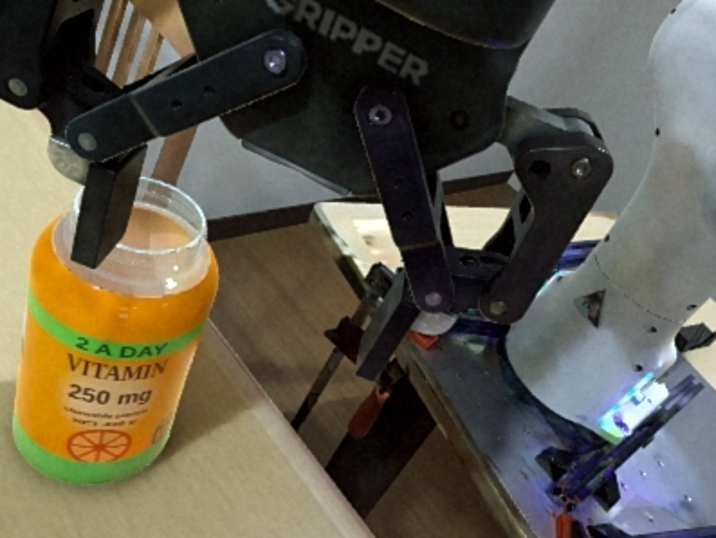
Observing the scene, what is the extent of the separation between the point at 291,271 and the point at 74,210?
1.550 meters

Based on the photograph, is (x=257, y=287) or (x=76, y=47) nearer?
(x=76, y=47)

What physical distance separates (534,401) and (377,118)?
55.8 cm

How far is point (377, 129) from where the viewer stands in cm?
14.0

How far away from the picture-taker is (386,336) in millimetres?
185

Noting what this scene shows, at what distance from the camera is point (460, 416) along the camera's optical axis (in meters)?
0.585

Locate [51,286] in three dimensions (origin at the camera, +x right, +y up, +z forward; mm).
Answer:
(-140, -8, 292)

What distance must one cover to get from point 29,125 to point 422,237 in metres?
0.590

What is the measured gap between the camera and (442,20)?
0.110 m

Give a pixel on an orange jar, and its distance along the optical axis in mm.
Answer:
(132, 338), 301 mm

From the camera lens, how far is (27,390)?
0.340 m

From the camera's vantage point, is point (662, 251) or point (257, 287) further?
point (257, 287)

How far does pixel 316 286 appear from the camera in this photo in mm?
1833

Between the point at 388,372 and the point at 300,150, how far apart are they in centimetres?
56.2

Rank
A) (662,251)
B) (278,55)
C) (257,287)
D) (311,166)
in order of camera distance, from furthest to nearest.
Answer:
1. (257,287)
2. (662,251)
3. (311,166)
4. (278,55)

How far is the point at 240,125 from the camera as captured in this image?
15.2cm

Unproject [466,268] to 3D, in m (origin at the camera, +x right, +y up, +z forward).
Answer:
(0.033, 0.000, 0.174)

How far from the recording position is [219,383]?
470mm
